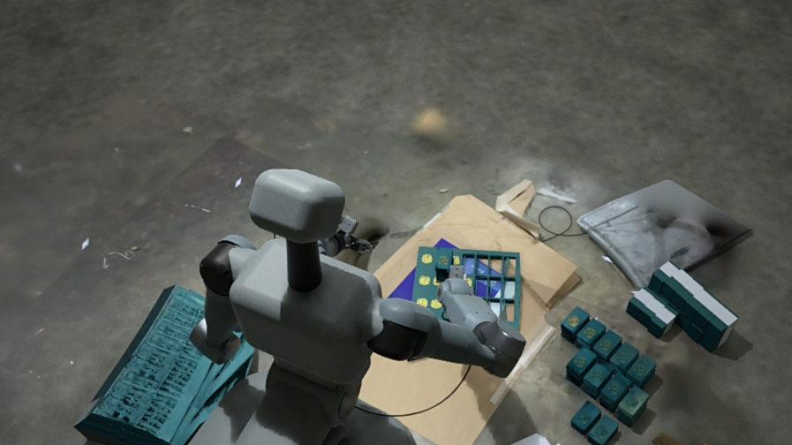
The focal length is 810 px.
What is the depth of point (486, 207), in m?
2.91
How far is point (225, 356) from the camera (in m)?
2.07
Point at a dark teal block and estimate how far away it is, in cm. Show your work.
Location: (667, 317)
Opposite edges: (650, 333), (675, 310)
Size in the image = √((675 − 650)² + (333 − 310)²) = 34 px
Real size ≈ 10.8 cm
Distance = focal length × real size / size in the image = 810 × 10.8 / 34 = 257.3 cm
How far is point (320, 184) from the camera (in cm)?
152.9
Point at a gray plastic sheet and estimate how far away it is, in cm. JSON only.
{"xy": [690, 238], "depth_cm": 278.2}
